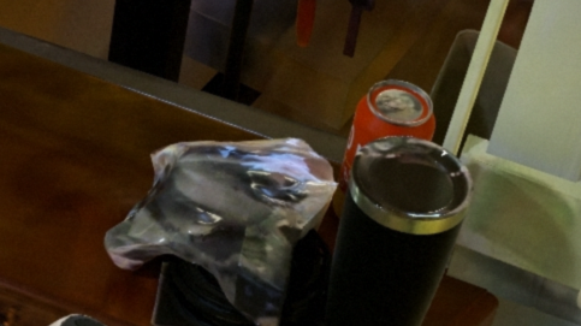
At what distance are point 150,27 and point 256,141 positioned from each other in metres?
1.156

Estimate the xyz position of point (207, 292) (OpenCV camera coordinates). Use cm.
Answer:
(-6.2, 9.8, 146.5)

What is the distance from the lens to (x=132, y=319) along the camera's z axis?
1488 millimetres

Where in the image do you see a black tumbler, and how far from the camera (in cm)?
(367, 290), 142.5 cm

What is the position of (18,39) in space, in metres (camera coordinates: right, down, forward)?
(-0.366, -0.167, 2.636)

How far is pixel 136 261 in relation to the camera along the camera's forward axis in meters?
1.485

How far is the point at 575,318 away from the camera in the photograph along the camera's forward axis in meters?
1.570

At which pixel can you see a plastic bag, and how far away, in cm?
(207,188), 149.6 cm

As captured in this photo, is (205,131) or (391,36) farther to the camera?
(391,36)

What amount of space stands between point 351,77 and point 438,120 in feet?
2.012

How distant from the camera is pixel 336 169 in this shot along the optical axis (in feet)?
5.445

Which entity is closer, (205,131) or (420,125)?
(420,125)

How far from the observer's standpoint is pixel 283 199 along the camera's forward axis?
149.7cm

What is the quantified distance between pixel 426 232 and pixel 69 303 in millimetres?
294

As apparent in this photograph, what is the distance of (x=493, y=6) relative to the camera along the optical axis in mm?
1398

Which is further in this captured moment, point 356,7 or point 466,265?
point 356,7

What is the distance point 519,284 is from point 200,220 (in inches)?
10.93

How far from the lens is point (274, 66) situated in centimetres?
312.9

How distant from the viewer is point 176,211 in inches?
58.07
